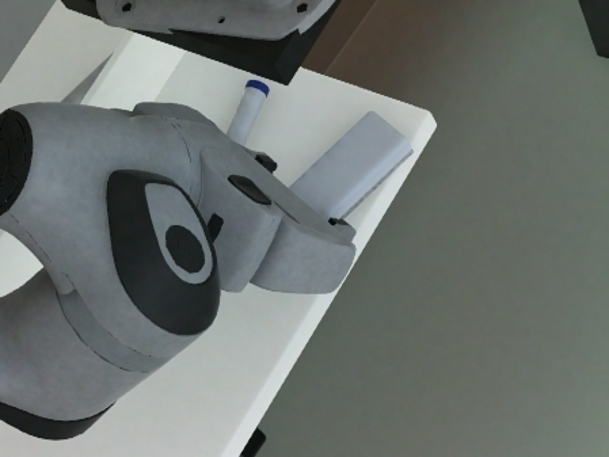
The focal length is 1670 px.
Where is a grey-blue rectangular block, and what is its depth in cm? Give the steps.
Pixel: (326, 182)
Edge pixels: (332, 146), (374, 190)
Size in pixels = sqrt((374 - 332)^2 + (190 - 146)^2) = 61 px
Physical size ≈ 4.6 cm
Distance from the camera = focal length * physical size / size in pixels = 1670 * 4.6 / 61 = 125.9 cm
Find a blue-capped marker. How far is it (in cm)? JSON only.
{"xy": [259, 90], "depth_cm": 130.2}
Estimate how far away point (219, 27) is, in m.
1.116
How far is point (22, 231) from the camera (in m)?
1.008
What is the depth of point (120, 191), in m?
1.009
